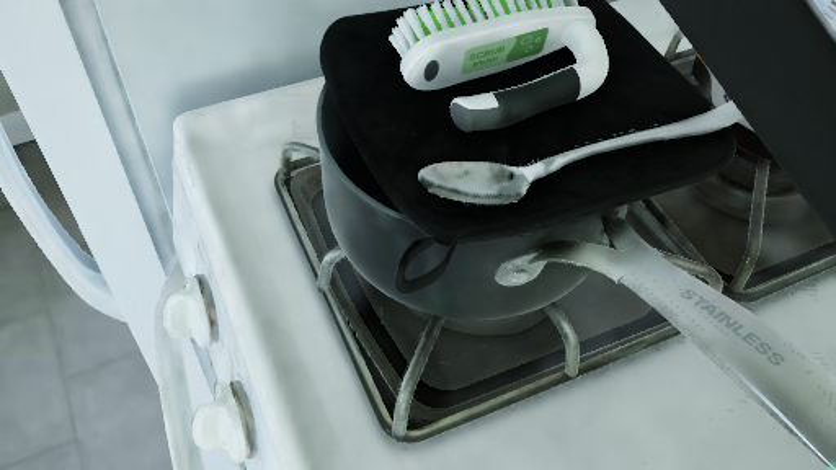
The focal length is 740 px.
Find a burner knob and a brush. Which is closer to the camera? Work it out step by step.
Burner knob: pixel (193, 310), depth ≈ 49.5 cm
Brush: pixel (521, 36), depth ≈ 37.4 cm
Comparison: 37.4 < 49.5
Closer: brush
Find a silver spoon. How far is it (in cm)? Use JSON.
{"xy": [440, 181], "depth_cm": 32.9}
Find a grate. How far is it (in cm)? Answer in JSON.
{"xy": [407, 384], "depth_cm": 37.0}
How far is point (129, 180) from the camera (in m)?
0.60
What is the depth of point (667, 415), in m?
0.41
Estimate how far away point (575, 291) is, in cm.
47.9
